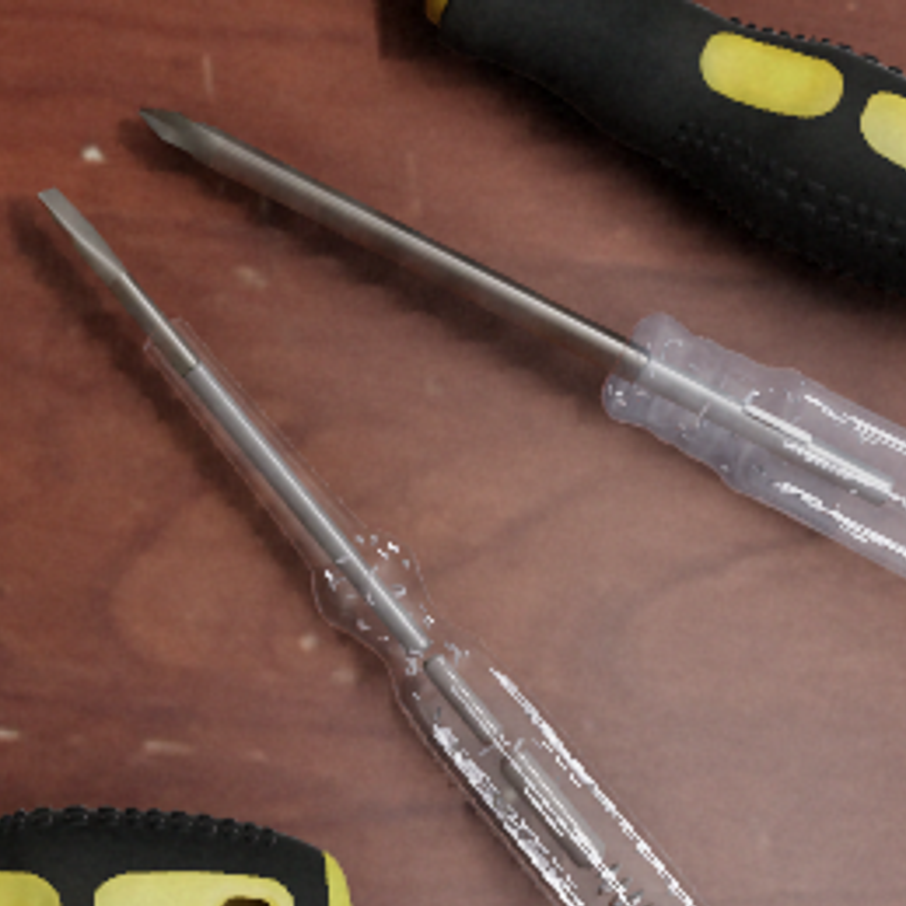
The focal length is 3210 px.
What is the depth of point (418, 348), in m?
0.41
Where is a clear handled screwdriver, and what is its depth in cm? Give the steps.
Position in the image: (823, 439)
Edge pixels: (621, 423), (674, 318)
Apparent size = sqrt((674 - 621)**2 + (423 - 318)**2) = 118 px
Real size ~ 1.5 cm
Depth = focal length * real size / apparent size = 3210 * 1.5 / 118 = 40.8 cm
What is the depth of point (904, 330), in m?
0.43
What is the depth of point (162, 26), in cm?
41.2
